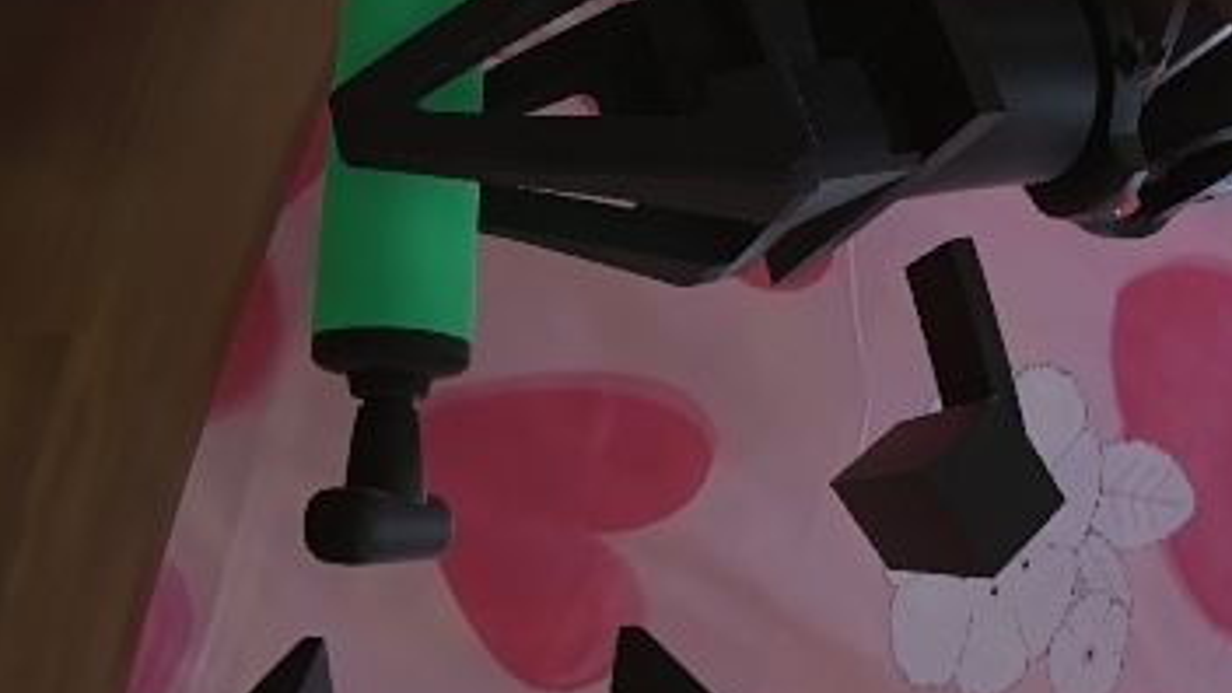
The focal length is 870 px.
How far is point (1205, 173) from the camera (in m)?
0.15
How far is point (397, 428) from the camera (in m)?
0.15
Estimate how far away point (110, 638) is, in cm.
35.5
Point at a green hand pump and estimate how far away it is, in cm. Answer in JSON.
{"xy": [390, 246], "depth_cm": 14.3}
